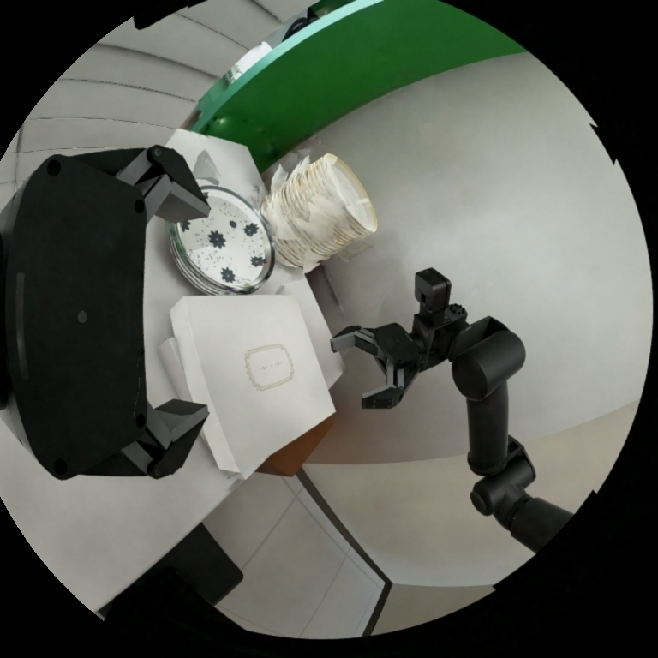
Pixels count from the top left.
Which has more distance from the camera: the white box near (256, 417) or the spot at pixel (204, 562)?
spot at pixel (204, 562)

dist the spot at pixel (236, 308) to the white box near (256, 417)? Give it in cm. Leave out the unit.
13.1

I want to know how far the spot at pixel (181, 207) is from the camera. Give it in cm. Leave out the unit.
10.4

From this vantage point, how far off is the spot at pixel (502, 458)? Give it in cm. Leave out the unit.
33.4

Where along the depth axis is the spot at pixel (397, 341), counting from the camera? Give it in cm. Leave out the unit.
36.2

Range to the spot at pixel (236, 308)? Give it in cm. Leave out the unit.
29.5

